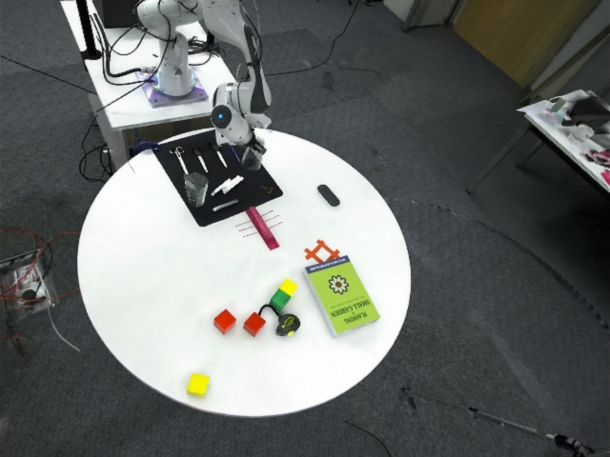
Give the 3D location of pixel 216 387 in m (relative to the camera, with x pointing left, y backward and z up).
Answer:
(0.257, -1.154, -0.462)

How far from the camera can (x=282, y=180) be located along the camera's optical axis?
1651 millimetres

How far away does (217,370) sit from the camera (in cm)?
117.9

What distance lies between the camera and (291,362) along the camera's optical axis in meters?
1.243

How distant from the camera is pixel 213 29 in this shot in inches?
46.29

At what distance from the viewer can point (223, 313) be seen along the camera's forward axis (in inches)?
48.33

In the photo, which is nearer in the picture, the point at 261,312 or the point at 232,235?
the point at 261,312

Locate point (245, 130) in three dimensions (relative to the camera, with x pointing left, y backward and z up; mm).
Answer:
(199, -1323, 326)

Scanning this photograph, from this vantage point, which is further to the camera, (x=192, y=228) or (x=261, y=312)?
(x=192, y=228)

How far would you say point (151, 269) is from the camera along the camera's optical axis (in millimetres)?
1304

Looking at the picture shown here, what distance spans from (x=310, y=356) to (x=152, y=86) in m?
1.286

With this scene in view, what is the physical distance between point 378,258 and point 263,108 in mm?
711

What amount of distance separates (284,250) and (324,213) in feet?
0.831

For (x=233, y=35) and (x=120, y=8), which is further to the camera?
(x=120, y=8)

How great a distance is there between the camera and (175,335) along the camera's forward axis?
1.207m

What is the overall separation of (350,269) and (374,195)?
43.6 cm

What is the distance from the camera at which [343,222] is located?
5.259ft

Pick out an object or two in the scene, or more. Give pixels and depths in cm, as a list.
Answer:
- green book [338,301]: 135.0 cm
- red cube [254,319]: 124.1 cm
- yellow cube [194,389]: 109.1 cm
- mat [253,185]: 159.7 cm
